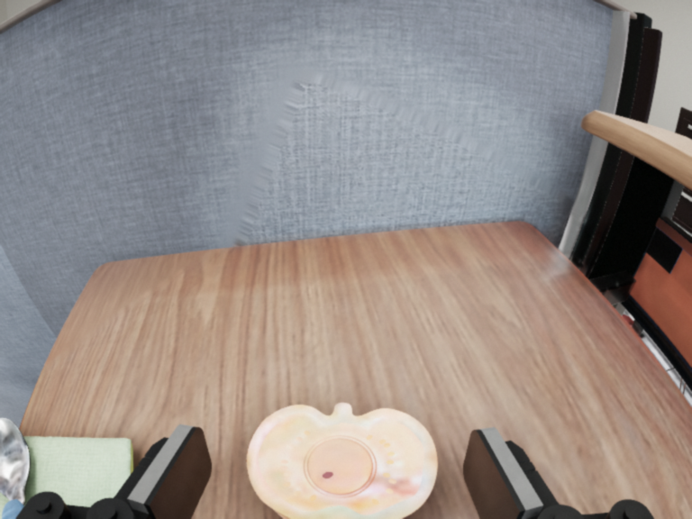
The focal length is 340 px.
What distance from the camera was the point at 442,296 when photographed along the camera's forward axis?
20.3cm

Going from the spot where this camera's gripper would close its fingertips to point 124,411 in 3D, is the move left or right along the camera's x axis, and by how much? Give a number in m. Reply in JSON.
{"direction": "left", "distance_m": 0.108}

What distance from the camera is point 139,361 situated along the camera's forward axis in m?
0.159

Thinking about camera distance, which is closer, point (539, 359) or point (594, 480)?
point (594, 480)

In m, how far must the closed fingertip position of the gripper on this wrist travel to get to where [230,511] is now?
0.057

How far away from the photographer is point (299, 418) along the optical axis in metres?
0.109

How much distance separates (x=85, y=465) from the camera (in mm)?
98

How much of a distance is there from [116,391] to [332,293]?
0.462 ft

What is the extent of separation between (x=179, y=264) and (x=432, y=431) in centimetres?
20.4

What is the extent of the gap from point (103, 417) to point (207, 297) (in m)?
0.101

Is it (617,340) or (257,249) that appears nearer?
(617,340)

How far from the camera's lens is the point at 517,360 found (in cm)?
16.0

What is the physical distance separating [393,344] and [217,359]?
0.307 ft

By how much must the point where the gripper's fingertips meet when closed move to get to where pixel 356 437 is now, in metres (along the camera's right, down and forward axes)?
(0.007, -0.001, 0.005)

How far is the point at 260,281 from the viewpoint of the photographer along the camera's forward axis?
216mm

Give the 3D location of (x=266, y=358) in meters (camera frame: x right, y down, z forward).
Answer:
(-0.041, 0.051, 0.166)

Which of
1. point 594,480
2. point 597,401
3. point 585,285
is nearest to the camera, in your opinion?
point 594,480

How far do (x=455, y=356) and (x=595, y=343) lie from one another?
0.095m

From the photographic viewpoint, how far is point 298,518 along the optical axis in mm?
77

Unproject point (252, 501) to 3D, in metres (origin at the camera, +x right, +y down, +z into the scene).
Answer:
(-0.037, 0.095, 0.106)

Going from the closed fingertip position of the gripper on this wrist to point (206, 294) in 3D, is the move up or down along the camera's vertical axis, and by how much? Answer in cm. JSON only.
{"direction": "up", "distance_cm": 3.8}

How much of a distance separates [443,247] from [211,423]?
0.196 metres

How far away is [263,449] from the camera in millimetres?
97

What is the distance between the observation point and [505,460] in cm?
7.2

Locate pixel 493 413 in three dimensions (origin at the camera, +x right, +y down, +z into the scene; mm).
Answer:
(69, 72, 136)

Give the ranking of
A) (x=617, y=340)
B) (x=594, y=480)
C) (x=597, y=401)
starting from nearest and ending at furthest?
(x=594, y=480) → (x=597, y=401) → (x=617, y=340)

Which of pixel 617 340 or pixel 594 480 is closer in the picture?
pixel 594 480
